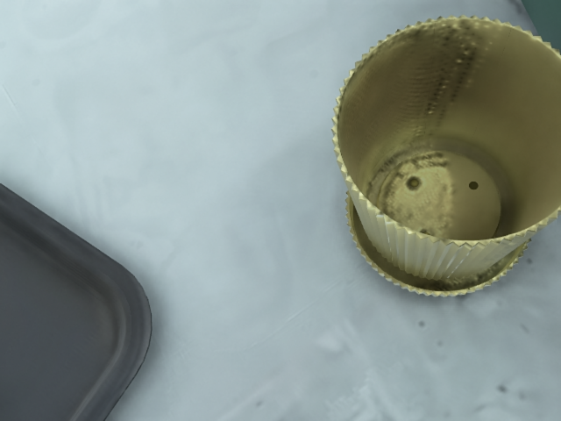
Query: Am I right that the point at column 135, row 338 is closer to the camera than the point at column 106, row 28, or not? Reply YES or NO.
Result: YES.
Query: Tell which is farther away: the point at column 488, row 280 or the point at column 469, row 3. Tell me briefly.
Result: I think the point at column 469, row 3.
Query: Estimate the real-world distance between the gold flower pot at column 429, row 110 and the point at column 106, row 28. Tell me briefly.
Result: They're about 213 millimeters apart.
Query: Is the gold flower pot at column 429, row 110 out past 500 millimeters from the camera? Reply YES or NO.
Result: NO.
